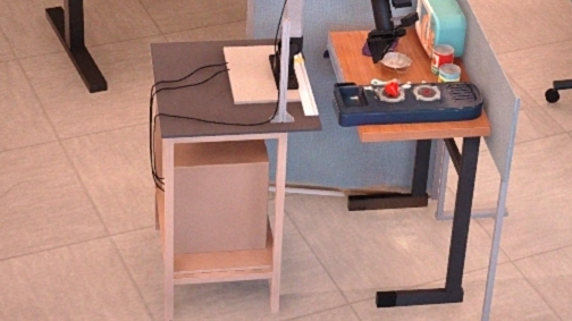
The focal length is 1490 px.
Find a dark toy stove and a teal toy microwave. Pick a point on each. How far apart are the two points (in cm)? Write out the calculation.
Dark toy stove: at (463, 107), depth ~ 445.3 cm
Teal toy microwave: at (435, 28), depth ~ 469.7 cm
Gap across the image ~ 24.9 cm
Depth gap = 469.7 - 445.3 = 24.4 cm
Distance = sqrt(gap across the image**2 + depth gap**2) = sqrt(24.9**2 + 24.4**2) = 34.9 cm
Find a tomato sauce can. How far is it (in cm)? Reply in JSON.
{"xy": [446, 55], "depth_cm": 464.0}
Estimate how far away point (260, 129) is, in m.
4.367
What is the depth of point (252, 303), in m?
4.780
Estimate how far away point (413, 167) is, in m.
5.212
